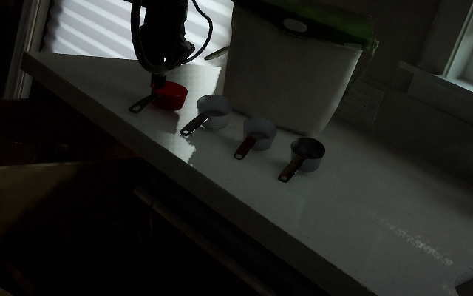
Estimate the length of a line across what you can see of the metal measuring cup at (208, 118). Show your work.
Actual size ~ 5.1 cm
Edges: (197, 112), (223, 127)
Apparent size = sqrt((223 - 197)**2 + (127 - 112)**2) = 30 px
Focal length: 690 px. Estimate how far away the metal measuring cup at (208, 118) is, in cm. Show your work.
Depth = focal length * actual size / apparent size = 690 * 5.1 / 30 = 117.3 cm
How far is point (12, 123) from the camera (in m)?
1.22
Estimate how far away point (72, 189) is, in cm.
104.2
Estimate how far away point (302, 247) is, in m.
0.84
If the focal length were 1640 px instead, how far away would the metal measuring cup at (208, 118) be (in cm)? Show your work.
Depth = focal length * actual size / apparent size = 1640 * 5.1 / 30 = 278.8 cm
